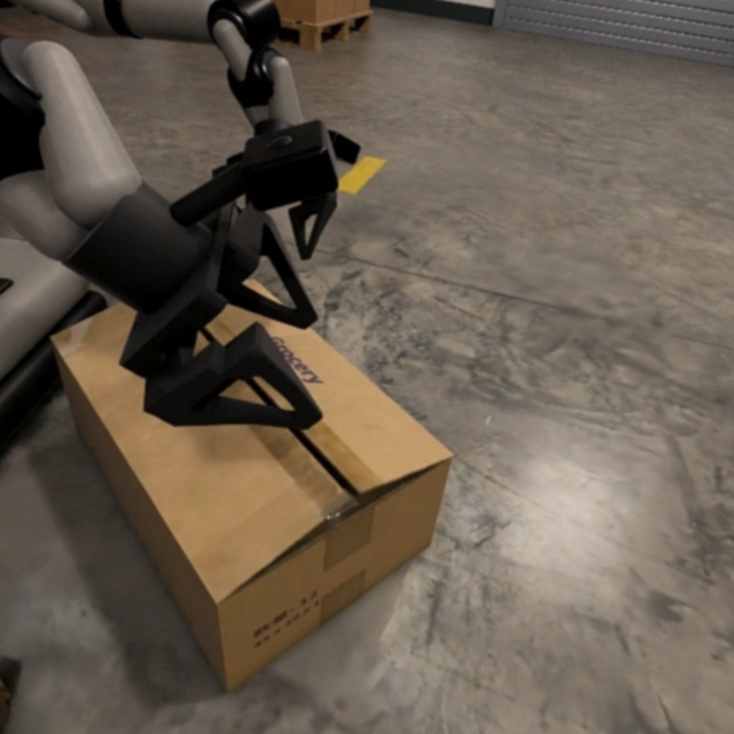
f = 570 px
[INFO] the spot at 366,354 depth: 106.8 centimeters
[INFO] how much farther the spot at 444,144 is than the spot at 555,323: 91.9 centimeters
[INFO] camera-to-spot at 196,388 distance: 27.5 centimeters
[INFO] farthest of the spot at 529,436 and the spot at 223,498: The spot at 529,436
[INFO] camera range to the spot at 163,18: 64.2 centimeters
